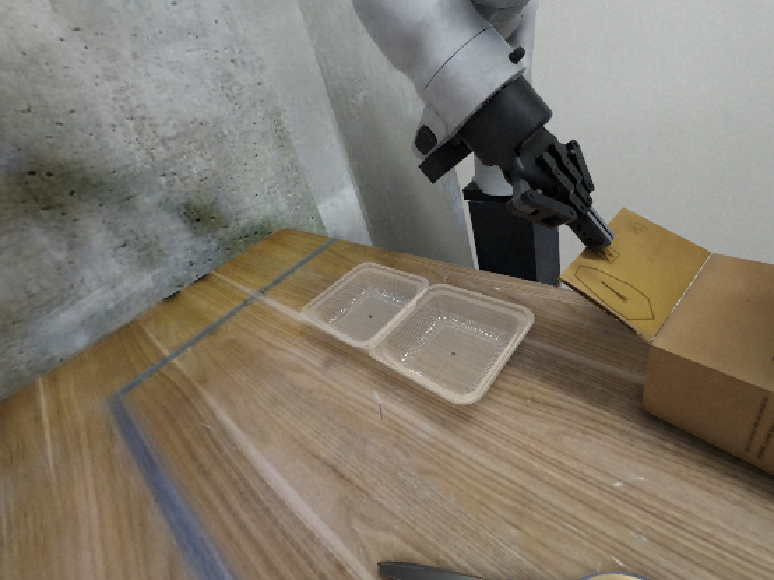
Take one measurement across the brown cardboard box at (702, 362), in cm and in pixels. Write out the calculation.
Physical span ≈ 16.8 cm
Opposite edges: (672, 423), (753, 259)
Span in the image = √((753 - 672)² + (423 - 259)²) = 183 px
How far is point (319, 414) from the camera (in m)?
0.42
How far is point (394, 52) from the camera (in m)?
0.33
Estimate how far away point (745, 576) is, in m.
0.23
